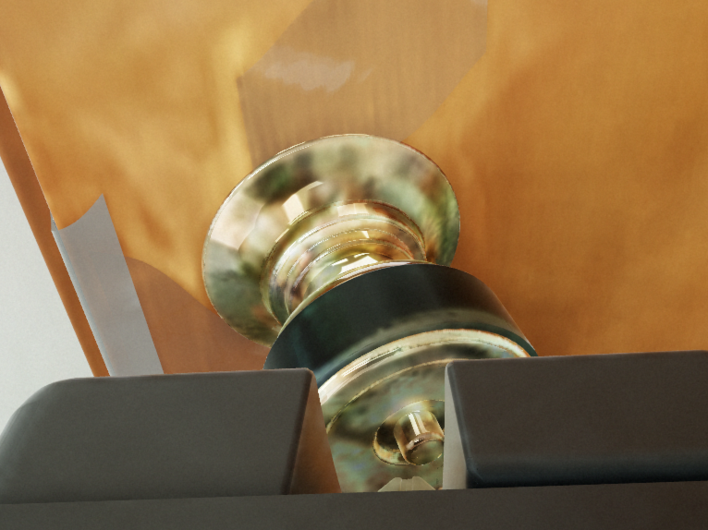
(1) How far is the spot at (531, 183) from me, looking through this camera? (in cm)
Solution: ~20.5 cm.
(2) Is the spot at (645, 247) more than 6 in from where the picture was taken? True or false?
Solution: True.
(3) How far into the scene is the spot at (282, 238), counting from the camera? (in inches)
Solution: ~7.1 in.
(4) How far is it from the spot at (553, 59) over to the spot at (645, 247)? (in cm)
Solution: ~7.7 cm.
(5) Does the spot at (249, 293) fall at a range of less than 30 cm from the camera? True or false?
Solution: True.
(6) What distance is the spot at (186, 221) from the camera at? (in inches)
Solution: ~7.1 in.
